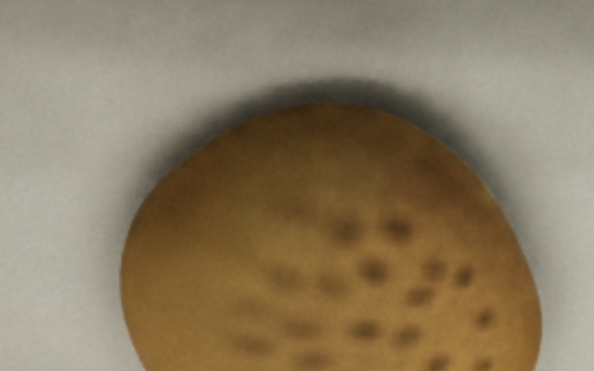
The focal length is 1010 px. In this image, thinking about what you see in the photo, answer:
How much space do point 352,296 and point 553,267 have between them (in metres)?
0.041

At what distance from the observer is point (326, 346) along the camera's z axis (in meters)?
0.149

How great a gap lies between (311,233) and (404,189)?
0.048 ft

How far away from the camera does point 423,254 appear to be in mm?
146

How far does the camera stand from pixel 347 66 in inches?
5.99

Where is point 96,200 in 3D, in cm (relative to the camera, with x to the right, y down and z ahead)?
(-3.2, 0.2, 16.6)

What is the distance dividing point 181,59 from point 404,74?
0.034 m

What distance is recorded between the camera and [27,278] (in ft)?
0.574

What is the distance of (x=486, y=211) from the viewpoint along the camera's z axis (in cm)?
15.0

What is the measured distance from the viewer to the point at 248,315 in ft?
0.489

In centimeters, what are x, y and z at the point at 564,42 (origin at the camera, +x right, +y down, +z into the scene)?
(4.0, -2.1, 14.8)

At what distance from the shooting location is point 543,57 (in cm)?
15.0

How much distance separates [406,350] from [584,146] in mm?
42

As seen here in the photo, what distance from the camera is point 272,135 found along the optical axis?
0.489 ft
